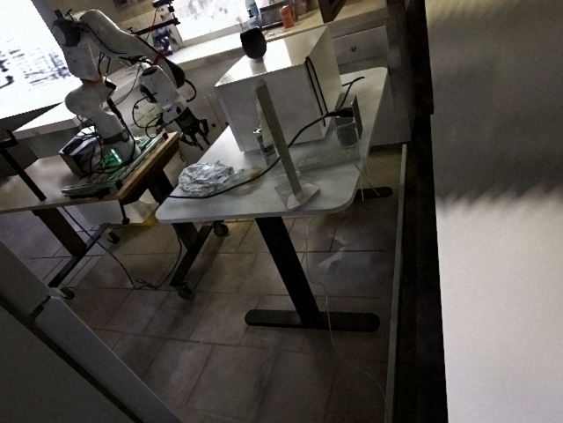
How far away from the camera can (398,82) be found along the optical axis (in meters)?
2.35

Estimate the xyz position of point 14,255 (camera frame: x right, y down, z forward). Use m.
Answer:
(-0.446, 0.073, 0.626)

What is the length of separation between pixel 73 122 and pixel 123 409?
2109 millimetres

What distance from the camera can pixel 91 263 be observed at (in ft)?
9.20

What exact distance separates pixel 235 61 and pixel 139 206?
128.9 centimetres

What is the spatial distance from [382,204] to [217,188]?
1195mm

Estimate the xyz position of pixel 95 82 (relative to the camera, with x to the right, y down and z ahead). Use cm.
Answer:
(-83.9, -58.1, 169.1)

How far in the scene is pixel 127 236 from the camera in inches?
115.88

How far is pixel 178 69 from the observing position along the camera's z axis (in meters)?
1.45

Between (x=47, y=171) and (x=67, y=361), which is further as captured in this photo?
(x=47, y=171)

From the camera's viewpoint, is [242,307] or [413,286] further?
[242,307]

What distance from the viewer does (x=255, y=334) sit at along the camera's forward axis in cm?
179.4

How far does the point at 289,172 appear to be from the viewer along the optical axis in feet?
3.75

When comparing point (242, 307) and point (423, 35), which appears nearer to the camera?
point (242, 307)

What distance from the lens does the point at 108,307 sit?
2309mm

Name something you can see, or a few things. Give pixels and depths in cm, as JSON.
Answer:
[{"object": "white checked cloth", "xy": [193, 177], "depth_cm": 159.0}, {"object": "folding desk lamp", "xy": [307, 191], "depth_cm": 121.2}, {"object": "cable", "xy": [150, 285], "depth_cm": 196.1}]

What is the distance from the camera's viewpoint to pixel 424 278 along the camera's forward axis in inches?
68.55

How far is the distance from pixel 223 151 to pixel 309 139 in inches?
17.54
